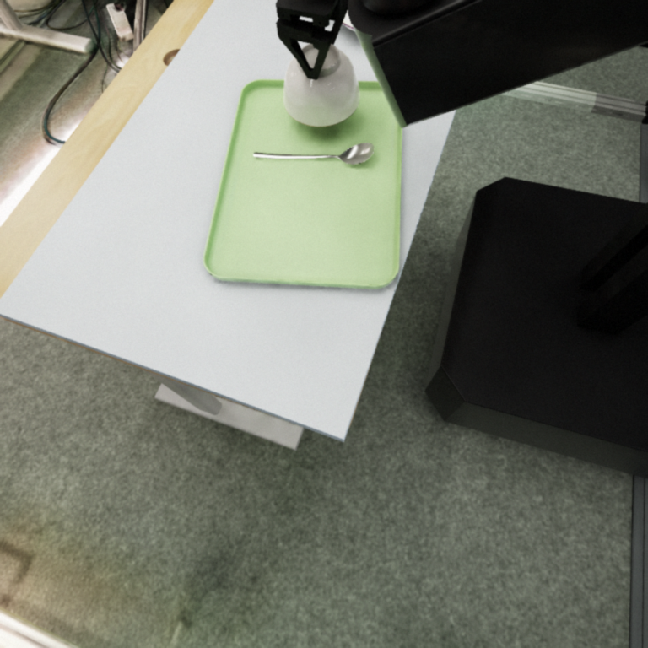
Work out which of the metal spoon at 355,157 and point 266,349 is closer to the camera.
Point 266,349
distance from camera to the bowl at 300,94? In cm, please.
Around 60.4 cm
Going by depth from the camera, is point 273,175 the nearer one relative to point 175,395? Write 1 for yes and 0 for no.
1
Checking: how far is point 235,310 from my camera right now? In cm, please.
Around 56.7 cm
In terms of distance to the camera, which is greater: point 348,190 or point 309,342?
Point 348,190
Distance of point 479,214 from the lens? In cm, please.
Around 106.6 cm
Kindly provide the distance between the metal spoon at 355,157 and the bowl at 300,94. In cm, please.
Around 11.6 cm
